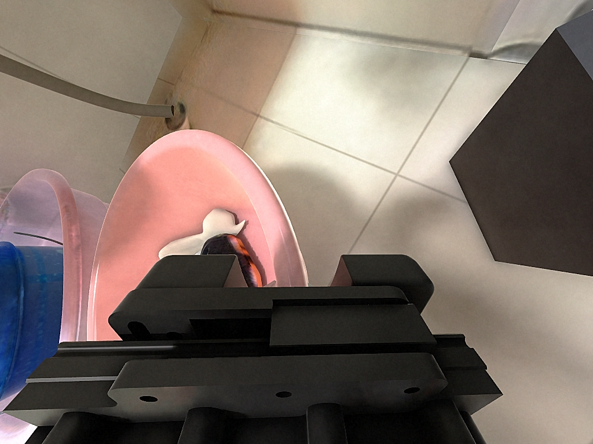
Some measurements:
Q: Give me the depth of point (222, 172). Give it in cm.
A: 18.3 centimeters
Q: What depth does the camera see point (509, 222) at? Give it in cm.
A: 19.3 centimeters
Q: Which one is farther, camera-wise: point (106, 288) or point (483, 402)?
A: Point (106, 288)
